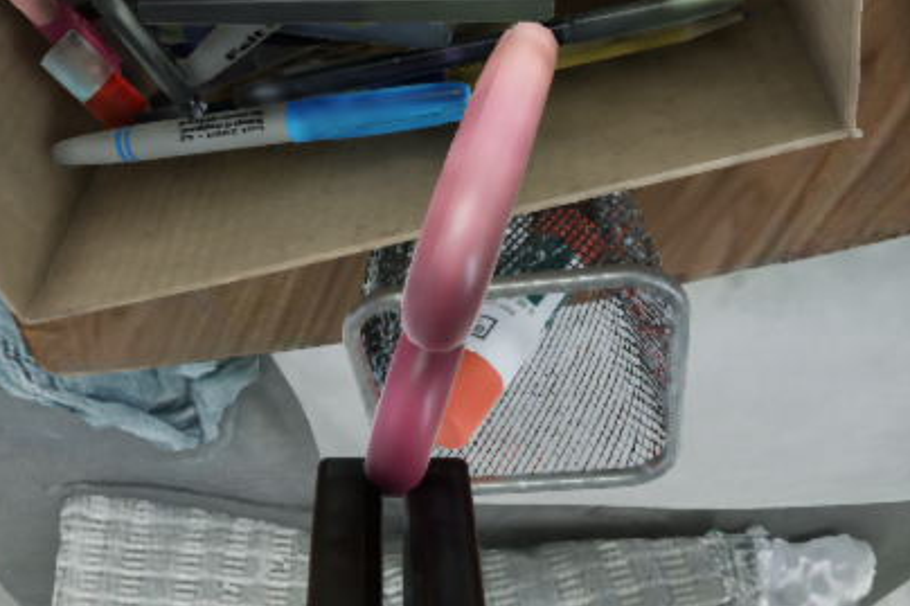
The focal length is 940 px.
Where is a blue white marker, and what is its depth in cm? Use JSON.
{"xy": [165, 140], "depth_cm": 28.8}
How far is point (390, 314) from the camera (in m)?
0.33
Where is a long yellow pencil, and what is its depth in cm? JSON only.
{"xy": [598, 50], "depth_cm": 25.3}
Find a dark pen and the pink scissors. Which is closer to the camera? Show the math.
Dark pen: at (291, 84), depth ≈ 26.8 cm
Pink scissors: at (426, 361), depth ≈ 9.0 cm
Compare the depths: 9.0 < 26.8
Closer: pink scissors
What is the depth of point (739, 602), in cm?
121.9
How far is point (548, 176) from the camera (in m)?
0.25
